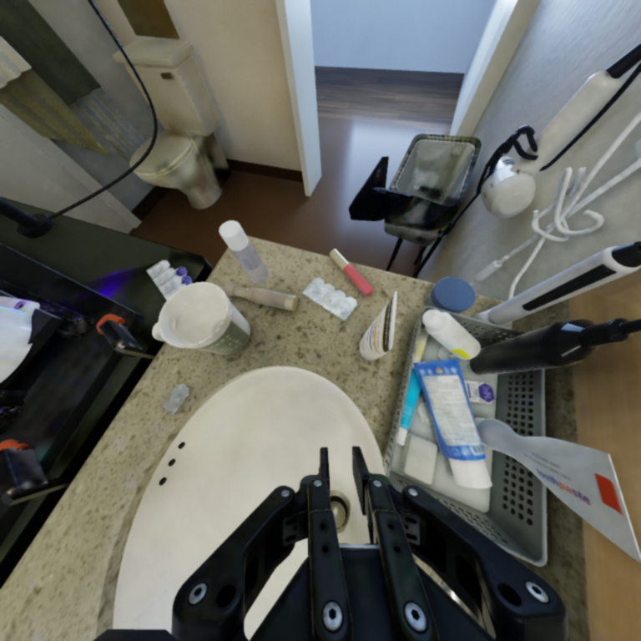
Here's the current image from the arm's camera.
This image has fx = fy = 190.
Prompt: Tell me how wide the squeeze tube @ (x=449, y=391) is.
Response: My estimate is 5.1 centimetres.

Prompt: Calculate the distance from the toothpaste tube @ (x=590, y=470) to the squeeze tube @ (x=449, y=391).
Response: Straight line: 12.6 centimetres.

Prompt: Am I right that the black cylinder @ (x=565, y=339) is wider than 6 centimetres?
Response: nope

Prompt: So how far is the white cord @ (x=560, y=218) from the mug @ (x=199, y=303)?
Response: My estimate is 53.3 centimetres.

